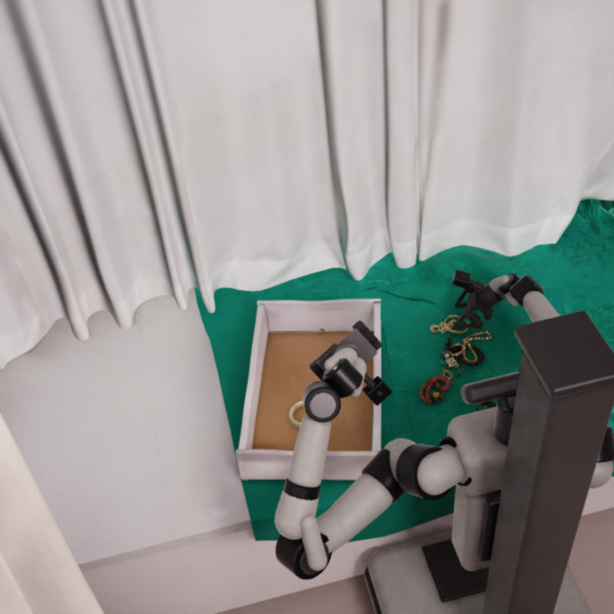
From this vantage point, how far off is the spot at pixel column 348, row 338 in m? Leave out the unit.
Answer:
1.59
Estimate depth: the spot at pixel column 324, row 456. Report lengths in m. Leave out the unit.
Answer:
1.47
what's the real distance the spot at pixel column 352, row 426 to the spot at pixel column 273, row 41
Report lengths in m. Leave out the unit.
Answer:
0.94
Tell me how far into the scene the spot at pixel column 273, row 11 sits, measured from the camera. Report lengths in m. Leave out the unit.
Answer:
1.88
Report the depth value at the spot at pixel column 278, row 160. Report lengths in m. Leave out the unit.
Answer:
2.16
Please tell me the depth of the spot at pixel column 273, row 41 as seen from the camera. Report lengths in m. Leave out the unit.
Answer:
1.93
